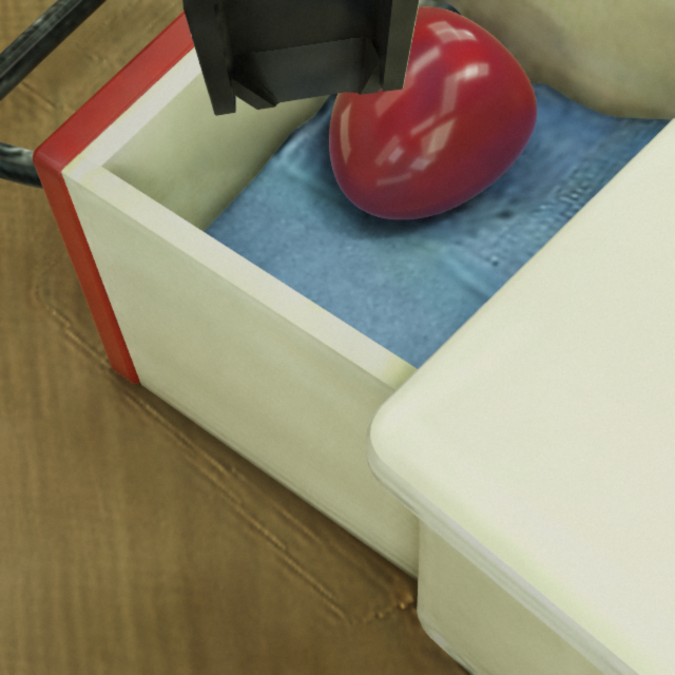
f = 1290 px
distance camera the surface at (603,572)
Use mm.
Answer: Around 182 mm
I want to know how far the red toy fruit at pixel (475,83) is from the camera. Use mm.
Answer: Around 264 mm
Tell me if the surface at (578,181) is nearer to the camera than 100 mm. Write 1 for yes and 0 for no.
Answer: 0
